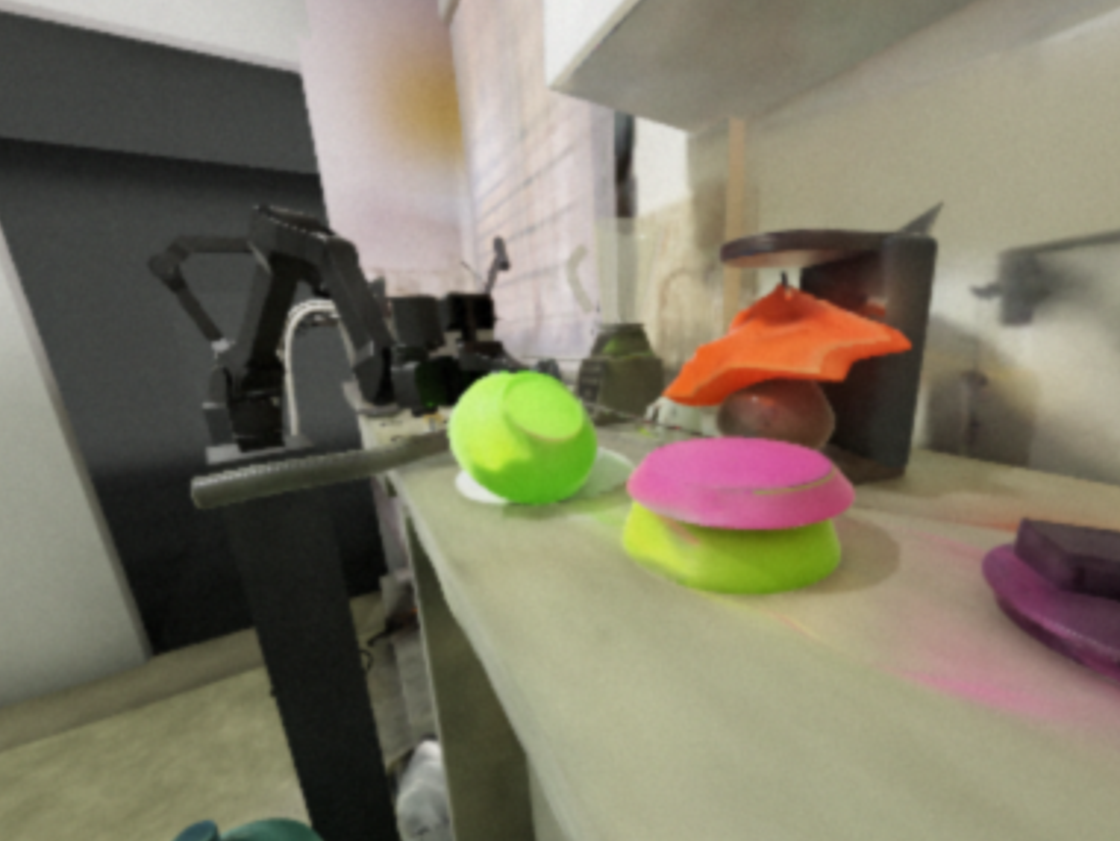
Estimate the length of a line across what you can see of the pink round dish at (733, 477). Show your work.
Actual size: about 16.6 cm
Opposite edges: (626, 483), (849, 483)
Size in the image = 849 - 626 = 223 px
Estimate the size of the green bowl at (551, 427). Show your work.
Actual size: about 14.5 cm
Opposite edges: (450, 439), (596, 439)
Size in the image = 596 - 450 = 146 px
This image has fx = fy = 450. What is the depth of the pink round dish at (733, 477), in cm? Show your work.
Distance = focal length * actual size / size in the image = 450 * 16.6 / 223 = 33.5 cm
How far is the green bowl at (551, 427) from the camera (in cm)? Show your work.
Distance = focal length * actual size / size in the image = 450 * 14.5 / 146 = 44.7 cm
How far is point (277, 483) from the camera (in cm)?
53.4
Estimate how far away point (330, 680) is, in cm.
86.0
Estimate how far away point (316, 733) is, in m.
0.859
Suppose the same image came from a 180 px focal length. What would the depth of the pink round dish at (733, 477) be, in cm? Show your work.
Distance = focal length * actual size / size in the image = 180 * 16.6 / 223 = 13.4 cm
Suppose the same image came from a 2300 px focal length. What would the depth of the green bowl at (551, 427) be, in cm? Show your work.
Distance = focal length * actual size / size in the image = 2300 * 14.5 / 146 = 228.4 cm
